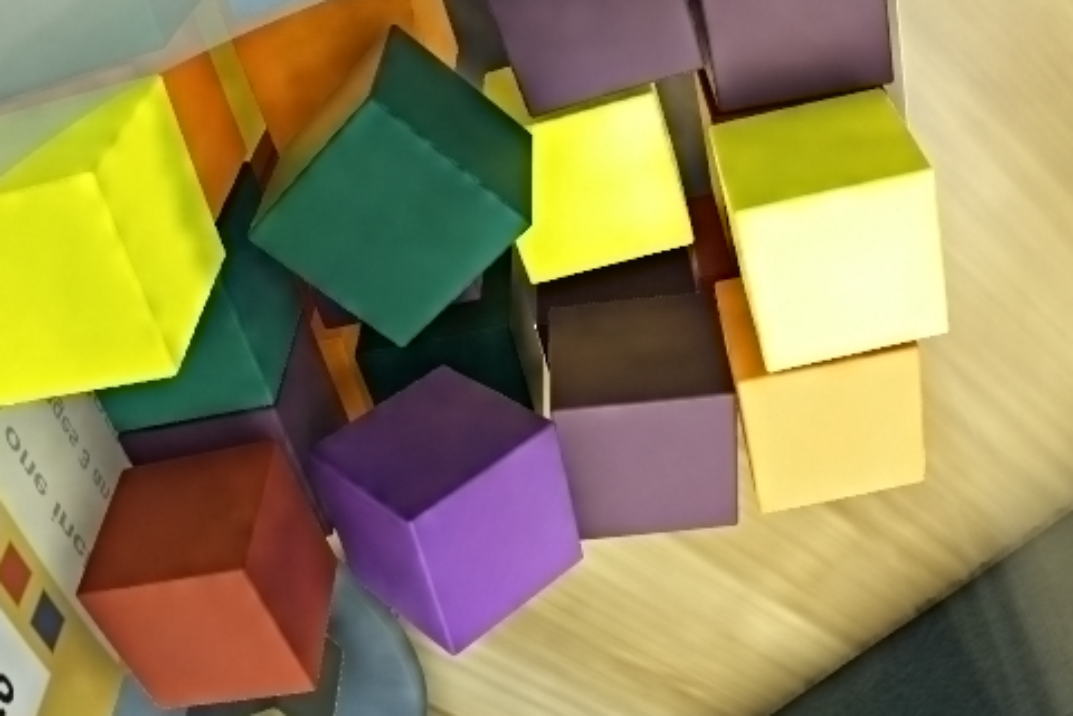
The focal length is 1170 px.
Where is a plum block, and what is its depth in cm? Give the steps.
Location: (618, 446)
Edges: (632, 300), (656, 532)
Size in pixels = sqrt((656 - 632)^2 + (532 - 300)^2) = 233 px
Actual size: about 3.4 cm
Depth = focal length * actual size / size in pixels = 1170 * 3.4 / 233 = 17.1 cm
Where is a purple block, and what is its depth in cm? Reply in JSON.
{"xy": [441, 482], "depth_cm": 15.0}
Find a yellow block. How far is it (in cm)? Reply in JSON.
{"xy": [812, 269], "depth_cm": 14.2}
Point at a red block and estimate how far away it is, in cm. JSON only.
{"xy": [215, 623], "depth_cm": 14.5}
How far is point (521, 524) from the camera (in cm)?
15.9
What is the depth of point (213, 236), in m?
0.136
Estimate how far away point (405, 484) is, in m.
0.151
